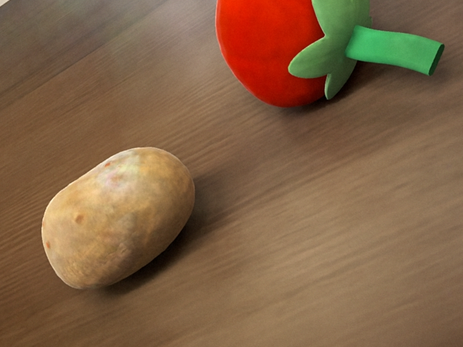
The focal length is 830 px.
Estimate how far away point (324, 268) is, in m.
0.231
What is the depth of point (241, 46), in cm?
26.8
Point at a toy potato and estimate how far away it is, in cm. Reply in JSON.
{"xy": [84, 222], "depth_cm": 26.3}
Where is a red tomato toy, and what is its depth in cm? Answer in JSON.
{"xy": [298, 26], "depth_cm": 25.8}
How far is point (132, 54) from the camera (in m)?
0.408
